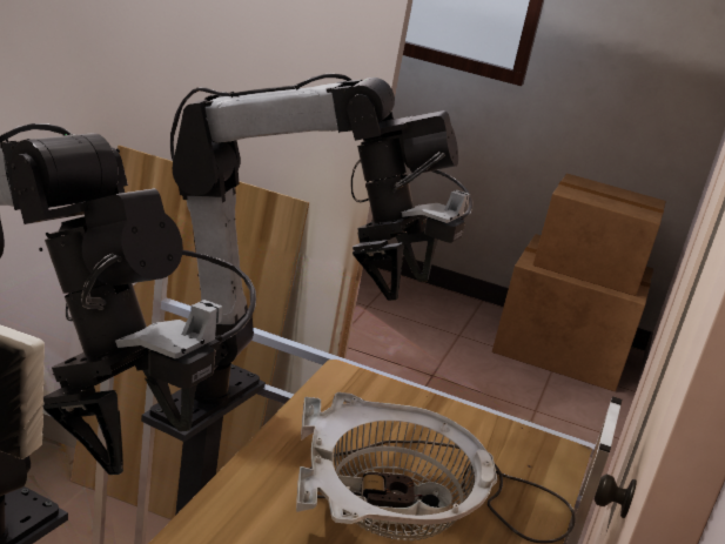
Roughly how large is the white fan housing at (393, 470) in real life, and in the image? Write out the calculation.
Physical size ≈ 24.6 cm
Opposite edges: (311, 454), (490, 490)
Size in pixels = √((490 − 311)² + (490 − 454)²) = 183 px
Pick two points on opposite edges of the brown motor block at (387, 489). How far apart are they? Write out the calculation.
Physical size ≈ 7.5 cm
Opposite edges: (360, 487), (414, 492)
Size in pixels = √((414 − 360)² + (492 − 487)²) = 54 px
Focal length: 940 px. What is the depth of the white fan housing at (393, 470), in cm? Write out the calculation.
Depth = focal length × physical size ÷ size in pixels = 940 × 24.6 ÷ 183 = 126.4 cm
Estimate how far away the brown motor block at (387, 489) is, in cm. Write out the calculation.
Depth = focal length × physical size ÷ size in pixels = 940 × 7.5 ÷ 54 = 130.6 cm
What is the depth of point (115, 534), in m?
2.512
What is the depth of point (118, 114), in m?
2.341
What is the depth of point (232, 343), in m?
1.389
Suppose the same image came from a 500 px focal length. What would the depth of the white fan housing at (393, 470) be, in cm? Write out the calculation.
Depth = focal length × physical size ÷ size in pixels = 500 × 24.6 ÷ 183 = 67.2 cm
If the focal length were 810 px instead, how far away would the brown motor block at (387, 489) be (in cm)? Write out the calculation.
Depth = focal length × physical size ÷ size in pixels = 810 × 7.5 ÷ 54 = 112.5 cm
